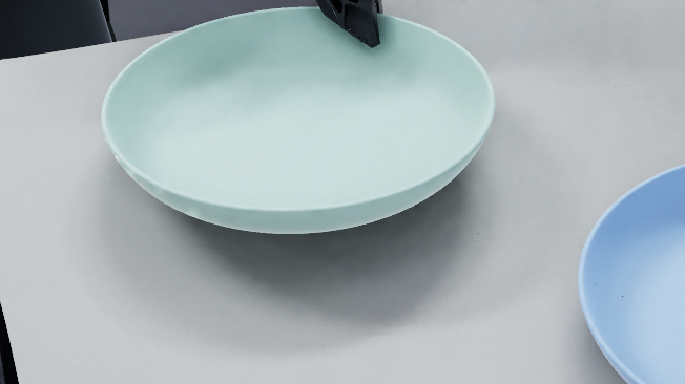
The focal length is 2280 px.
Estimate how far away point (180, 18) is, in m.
2.594
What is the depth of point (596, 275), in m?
1.053
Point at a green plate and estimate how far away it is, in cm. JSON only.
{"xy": [247, 88], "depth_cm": 118.5}
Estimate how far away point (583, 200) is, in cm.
112.1
